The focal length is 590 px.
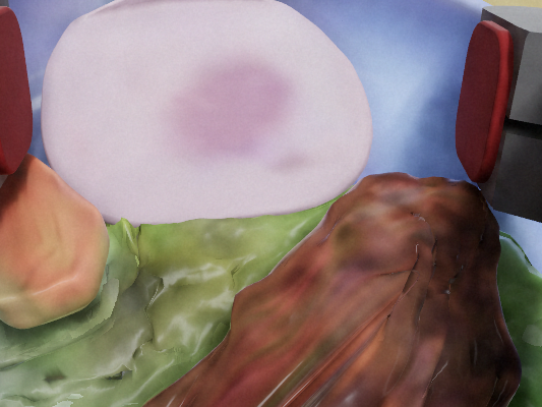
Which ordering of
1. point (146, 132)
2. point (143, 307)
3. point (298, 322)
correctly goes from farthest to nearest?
point (146, 132) > point (143, 307) > point (298, 322)

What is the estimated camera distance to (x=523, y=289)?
0.14 meters

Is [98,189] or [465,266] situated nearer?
[465,266]

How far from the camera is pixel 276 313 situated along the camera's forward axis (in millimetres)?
108

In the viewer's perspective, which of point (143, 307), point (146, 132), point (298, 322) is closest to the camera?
point (298, 322)

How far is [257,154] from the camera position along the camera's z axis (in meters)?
0.15

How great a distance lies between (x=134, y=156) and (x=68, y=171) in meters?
0.02

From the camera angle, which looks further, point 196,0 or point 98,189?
point 196,0

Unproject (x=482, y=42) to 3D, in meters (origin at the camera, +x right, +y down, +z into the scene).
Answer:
(0.044, -0.033, 0.123)

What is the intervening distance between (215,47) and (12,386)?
95mm

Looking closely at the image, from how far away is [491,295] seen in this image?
11.1 cm

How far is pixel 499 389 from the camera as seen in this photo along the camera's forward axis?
102 millimetres

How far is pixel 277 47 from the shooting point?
16.1 centimetres

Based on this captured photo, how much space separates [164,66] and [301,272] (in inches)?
2.89

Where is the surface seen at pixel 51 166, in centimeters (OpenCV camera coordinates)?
(-5.2, -0.9, 14.1)

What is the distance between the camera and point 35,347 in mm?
127

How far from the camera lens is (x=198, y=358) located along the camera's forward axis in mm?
126

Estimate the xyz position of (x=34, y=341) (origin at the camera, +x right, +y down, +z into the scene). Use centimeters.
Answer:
(-5.1, 3.0, 12.8)

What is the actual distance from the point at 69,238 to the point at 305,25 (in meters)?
0.09

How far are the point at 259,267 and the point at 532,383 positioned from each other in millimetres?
63

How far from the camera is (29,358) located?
0.12 m

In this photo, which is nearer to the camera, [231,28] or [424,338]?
[424,338]

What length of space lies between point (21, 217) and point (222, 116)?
5.5 cm
